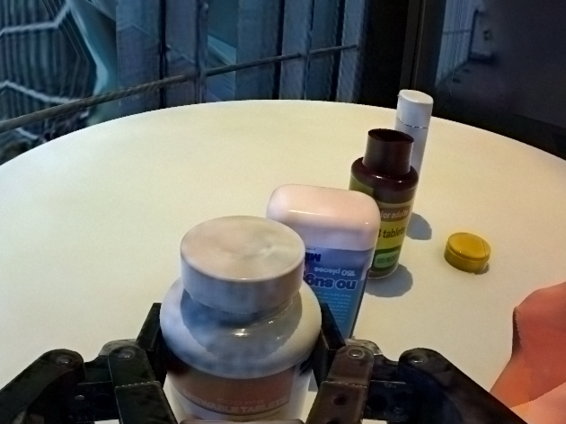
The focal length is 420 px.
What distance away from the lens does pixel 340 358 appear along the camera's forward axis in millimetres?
119

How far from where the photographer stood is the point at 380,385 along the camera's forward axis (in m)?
0.116

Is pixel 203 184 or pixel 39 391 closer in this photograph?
pixel 39 391

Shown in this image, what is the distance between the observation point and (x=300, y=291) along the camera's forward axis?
0.473ft

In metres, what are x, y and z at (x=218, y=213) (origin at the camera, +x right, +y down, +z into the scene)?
(-0.059, 0.001, 0.385)

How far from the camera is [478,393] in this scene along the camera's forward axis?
98 millimetres

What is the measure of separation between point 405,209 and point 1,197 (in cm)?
38.8

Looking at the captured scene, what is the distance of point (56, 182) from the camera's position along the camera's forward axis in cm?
41.1

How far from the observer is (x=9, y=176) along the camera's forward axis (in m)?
0.414

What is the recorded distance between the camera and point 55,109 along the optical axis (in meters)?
1.116

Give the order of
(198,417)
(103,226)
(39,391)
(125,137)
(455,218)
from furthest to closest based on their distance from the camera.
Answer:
(125,137) > (455,218) > (103,226) > (198,417) > (39,391)

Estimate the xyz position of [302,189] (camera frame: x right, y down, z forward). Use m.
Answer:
(0.010, -0.012, 0.223)

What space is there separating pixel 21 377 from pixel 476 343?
26.2cm

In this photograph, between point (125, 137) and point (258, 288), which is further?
point (125, 137)

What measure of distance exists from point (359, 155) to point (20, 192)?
41.2cm

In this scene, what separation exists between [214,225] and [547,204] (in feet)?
1.540

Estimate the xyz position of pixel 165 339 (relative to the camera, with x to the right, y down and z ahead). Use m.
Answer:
(-0.037, 0.042, 0.131)

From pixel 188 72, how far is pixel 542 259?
1510 mm

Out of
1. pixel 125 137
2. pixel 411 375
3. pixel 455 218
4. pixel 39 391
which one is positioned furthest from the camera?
pixel 125 137

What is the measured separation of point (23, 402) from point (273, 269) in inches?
3.05

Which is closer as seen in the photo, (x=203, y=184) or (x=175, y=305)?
(x=175, y=305)

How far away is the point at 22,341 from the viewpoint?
22.0cm

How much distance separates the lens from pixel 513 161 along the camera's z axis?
577 millimetres
